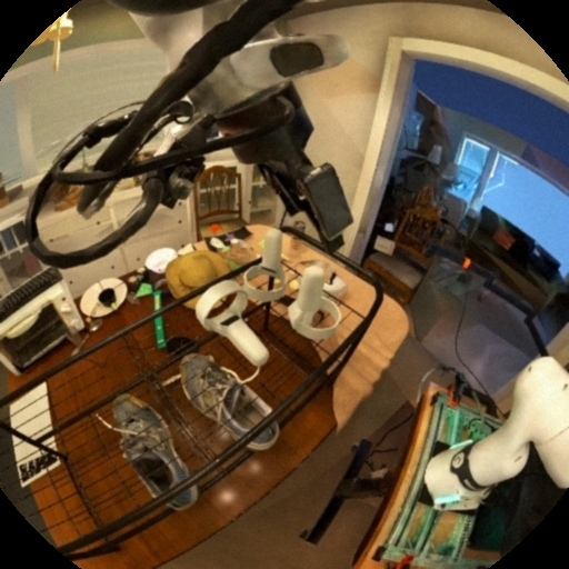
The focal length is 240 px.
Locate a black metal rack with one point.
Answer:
(313, 378)

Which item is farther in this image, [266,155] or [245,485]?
[245,485]

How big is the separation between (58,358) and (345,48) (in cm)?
103.8

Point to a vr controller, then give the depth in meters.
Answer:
(316, 273), 0.364 meters

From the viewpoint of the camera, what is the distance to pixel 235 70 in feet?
0.351

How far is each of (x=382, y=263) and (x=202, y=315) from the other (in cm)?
177.6

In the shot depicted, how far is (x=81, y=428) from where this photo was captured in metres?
0.424

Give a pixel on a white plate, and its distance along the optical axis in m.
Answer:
(90,300), 0.771 m

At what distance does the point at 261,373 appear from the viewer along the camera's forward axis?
0.691m

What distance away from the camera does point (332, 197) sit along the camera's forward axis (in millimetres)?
172

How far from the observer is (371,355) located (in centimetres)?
77.7

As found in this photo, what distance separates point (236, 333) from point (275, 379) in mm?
379

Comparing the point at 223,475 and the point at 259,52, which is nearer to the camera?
the point at 259,52

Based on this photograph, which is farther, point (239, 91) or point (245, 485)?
point (245, 485)

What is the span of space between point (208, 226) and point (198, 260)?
47.63 inches

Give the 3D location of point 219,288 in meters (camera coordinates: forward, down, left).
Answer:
(0.358, 0.006, 0.099)

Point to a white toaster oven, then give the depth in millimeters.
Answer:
(41, 321), 491 millimeters

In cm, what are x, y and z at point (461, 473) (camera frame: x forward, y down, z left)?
(27.9, 37.8, -35.3)

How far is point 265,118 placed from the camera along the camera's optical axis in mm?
144

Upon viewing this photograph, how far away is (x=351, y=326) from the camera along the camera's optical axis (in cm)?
88.0

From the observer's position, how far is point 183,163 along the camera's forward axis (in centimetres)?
11.1
